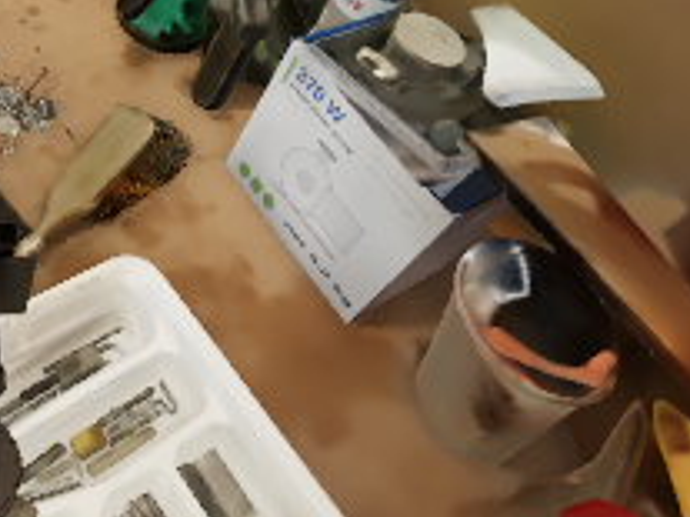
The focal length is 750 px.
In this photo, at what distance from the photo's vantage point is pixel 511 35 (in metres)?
0.665

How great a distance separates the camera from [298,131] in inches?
27.58

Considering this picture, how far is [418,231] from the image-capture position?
25.77 inches

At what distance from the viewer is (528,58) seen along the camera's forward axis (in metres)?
0.660

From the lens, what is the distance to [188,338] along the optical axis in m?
0.603

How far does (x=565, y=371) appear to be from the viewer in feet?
2.113

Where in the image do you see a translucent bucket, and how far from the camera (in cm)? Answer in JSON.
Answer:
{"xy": [545, 328], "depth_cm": 72.2}

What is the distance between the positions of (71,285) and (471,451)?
1.276ft

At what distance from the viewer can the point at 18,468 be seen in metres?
0.364

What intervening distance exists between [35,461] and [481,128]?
45.5 centimetres

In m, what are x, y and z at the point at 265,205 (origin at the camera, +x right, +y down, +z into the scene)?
(-0.085, -0.055, 0.772)

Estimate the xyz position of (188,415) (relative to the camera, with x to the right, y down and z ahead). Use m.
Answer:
(-0.132, 0.130, 0.621)

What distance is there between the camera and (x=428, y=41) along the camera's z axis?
662 mm

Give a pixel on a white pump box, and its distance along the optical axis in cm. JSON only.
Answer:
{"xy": [358, 85], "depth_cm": 64.9}
